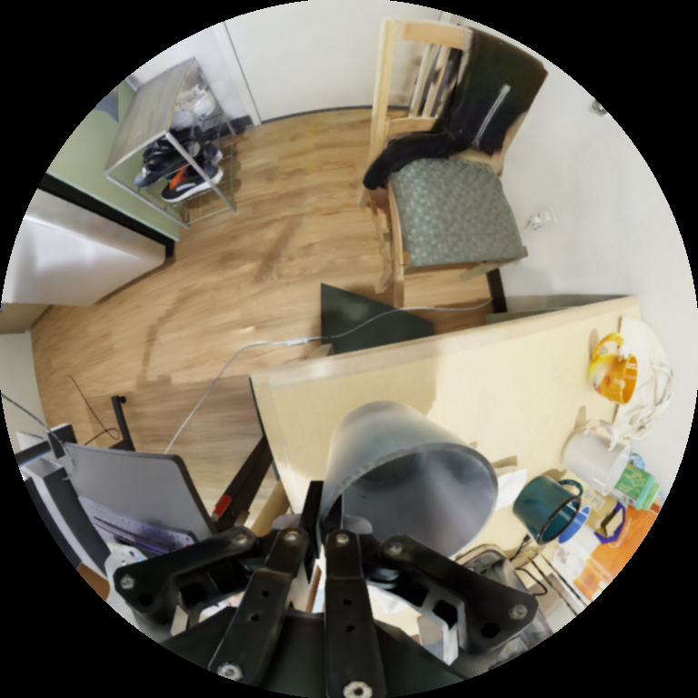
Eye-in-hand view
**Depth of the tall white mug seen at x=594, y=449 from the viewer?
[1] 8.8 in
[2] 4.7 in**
1

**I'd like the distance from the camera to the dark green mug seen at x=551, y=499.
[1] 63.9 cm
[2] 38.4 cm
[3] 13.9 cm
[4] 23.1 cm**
4

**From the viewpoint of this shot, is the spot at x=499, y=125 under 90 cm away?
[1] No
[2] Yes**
2

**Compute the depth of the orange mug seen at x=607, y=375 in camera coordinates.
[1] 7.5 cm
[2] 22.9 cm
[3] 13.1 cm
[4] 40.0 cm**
2

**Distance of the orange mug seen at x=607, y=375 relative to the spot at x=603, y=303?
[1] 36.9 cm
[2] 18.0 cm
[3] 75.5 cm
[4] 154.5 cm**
2

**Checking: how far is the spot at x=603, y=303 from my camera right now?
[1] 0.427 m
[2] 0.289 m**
2

